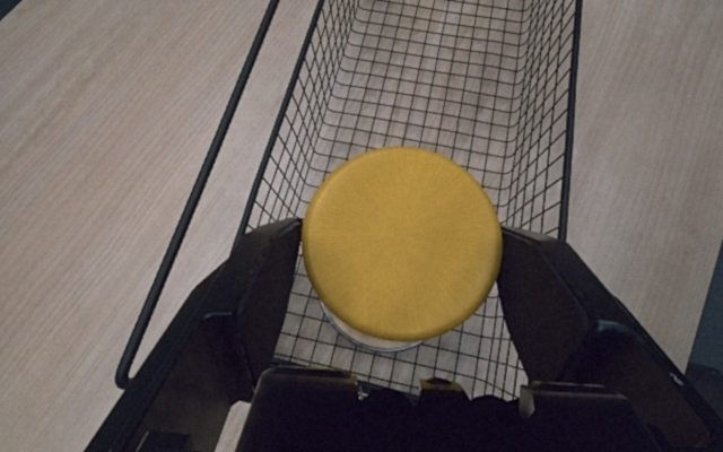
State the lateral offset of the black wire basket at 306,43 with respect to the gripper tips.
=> Best guess: 2.0 inches to the left.
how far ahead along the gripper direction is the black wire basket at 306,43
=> About 4.6 inches.
